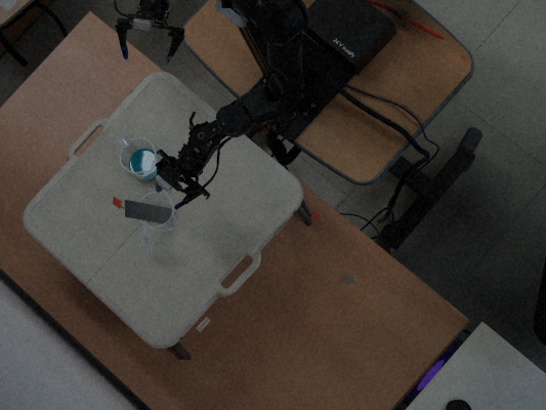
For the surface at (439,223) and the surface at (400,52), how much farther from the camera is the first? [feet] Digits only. 2.0
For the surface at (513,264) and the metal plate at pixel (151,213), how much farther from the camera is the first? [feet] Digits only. 2.7
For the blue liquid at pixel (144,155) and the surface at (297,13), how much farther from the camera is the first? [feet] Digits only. 1.7
